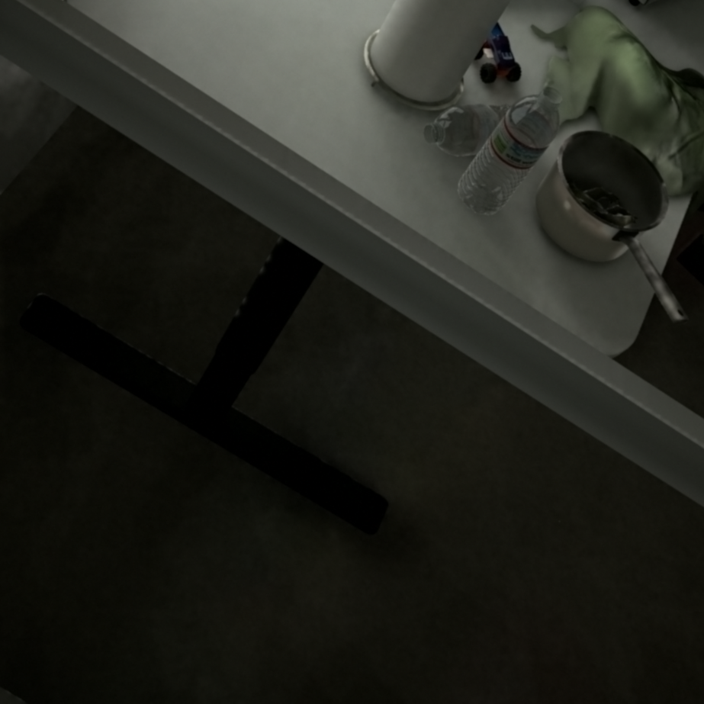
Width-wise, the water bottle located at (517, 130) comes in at 6 cm.
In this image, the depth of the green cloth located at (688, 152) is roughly 193 cm.
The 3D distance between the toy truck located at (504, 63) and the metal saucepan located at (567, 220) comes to 26 cm.
